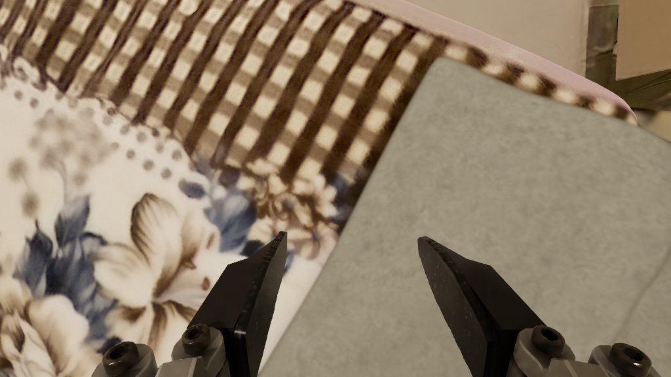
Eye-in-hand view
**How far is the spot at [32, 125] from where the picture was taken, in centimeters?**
27.1 centimeters, roughly.

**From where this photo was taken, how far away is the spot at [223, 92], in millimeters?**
The spot at [223, 92] sits about 246 millimeters away.

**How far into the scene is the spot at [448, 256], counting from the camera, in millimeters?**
Roughly 93 millimeters.

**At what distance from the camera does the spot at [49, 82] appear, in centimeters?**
The camera is 27.1 centimeters from the spot at [49, 82].

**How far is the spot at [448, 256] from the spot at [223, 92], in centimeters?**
Roughly 23.3 centimeters in a straight line.

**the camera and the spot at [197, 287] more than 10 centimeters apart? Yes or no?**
yes

